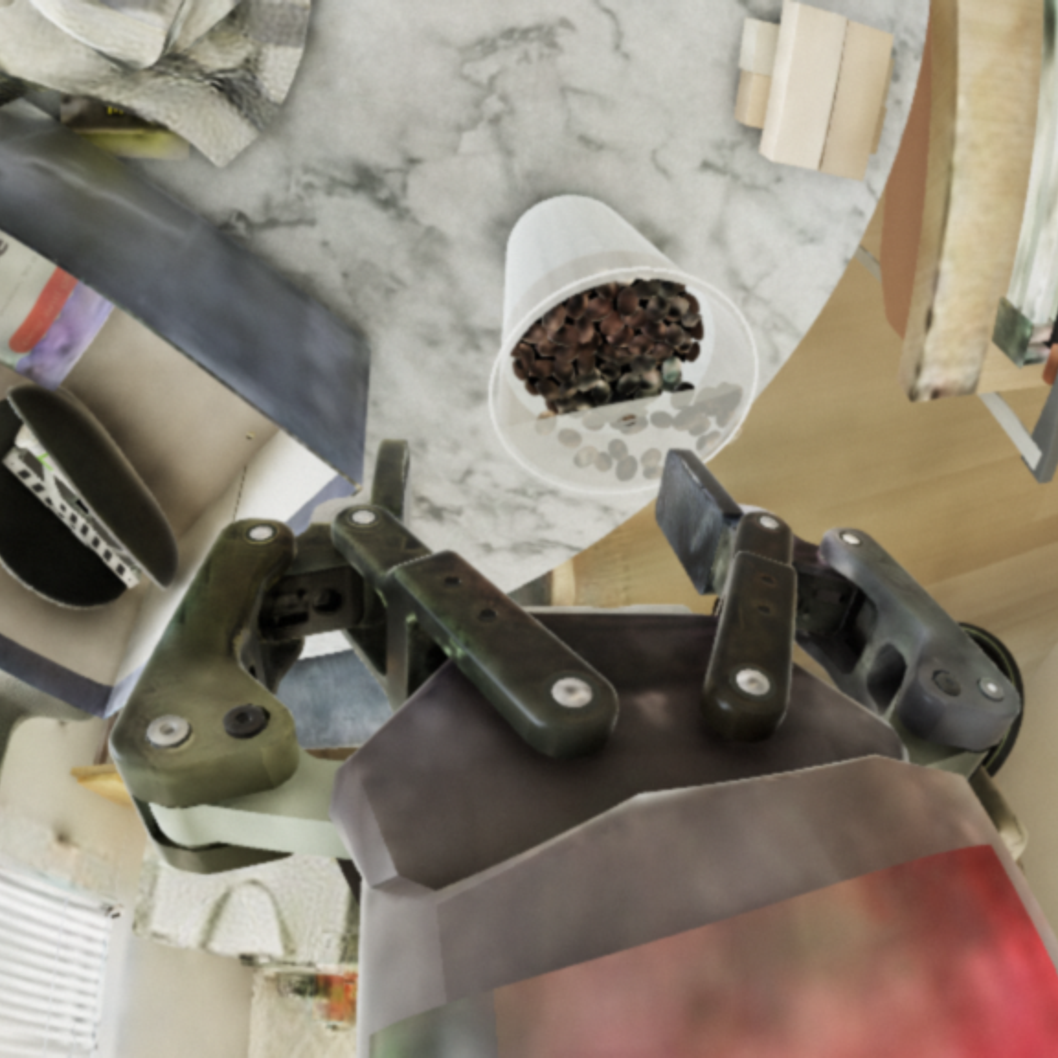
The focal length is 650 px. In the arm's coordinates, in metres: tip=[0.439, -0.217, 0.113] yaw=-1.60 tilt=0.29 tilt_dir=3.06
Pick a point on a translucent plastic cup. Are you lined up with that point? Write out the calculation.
Translucent plastic cup: pixel (715, 397)
Spot straight below the gripper: (508, 318)
Gap right in the image ≈ 0.074 m
Gap up in the image ≈ -0.010 m
Image right, in the arm's axes = (cos(yaw), sin(yaw)) = (cos(-1.60), sin(-1.60)) = (-0.029, -1.000)
Image up, in the arm's axes = (-sin(yaw), cos(yaw)) = (1.000, -0.029)
Move = gap right × image right + gap up × image up = 0.074 × (-0.029, -1.000) + (-0.010) × (1.000, -0.029) = (-0.012, -0.074) m
New position = tip + move = (0.439, -0.217) + (-0.012, -0.074) = (0.427, -0.291) m
Distance to move = √((-0.012)² + (-0.074)²) = 0.075 m
Lined up (within 0.02 m)? 0.075 ≥ 0.02, so no
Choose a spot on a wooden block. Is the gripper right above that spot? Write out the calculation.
Wooden block: pixel (864, 54)
Spot straight below the gripper: (508, 318)
Gap right in the image ≈ 0.151 m
Gap up in the image ≈ 0.121 m
Image right, in the arm's axes = (cos(yaw), sin(yaw)) = (cos(-1.60), sin(-1.60)) = (-0.029, -1.000)
Image up, in the arm's axes = (-sin(yaw), cos(yaw)) = (1.000, -0.029)
Move = gap right × image right + gap up × image up = 0.151 × (-0.029, -1.000) + 0.121 × (1.000, -0.029) = (0.117, -0.155) m
New position = tip + move = (0.439, -0.217) + (0.117, -0.155) = (0.556, -0.372) m
Distance to move = √(0.117² + (-0.155)²) = 0.194 m
Lined up (within 0.02 m)? 0.194 ≥ 0.02, so no
